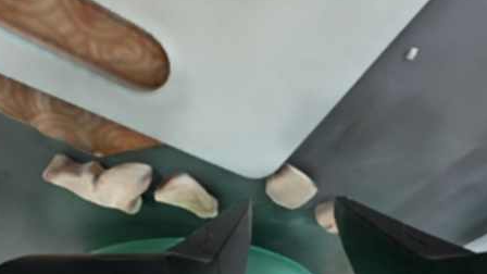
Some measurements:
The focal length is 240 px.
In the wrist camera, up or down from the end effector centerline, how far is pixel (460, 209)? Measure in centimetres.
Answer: 2.4 centimeters down
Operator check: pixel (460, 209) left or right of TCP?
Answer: right
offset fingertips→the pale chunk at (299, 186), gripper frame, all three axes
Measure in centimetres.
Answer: 0.5 centimeters right, then 0.4 centimeters up, then 1.6 centimeters forward
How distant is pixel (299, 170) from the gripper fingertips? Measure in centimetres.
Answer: ~2.8 centimeters
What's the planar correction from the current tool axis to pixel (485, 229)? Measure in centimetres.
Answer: 14.6 centimeters right, then 4.6 centimeters down
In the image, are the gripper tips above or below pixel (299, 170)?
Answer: below
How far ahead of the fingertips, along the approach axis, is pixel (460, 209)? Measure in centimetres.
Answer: ~4.2 centimeters
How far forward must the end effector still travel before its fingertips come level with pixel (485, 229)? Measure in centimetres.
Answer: ~5.2 centimeters
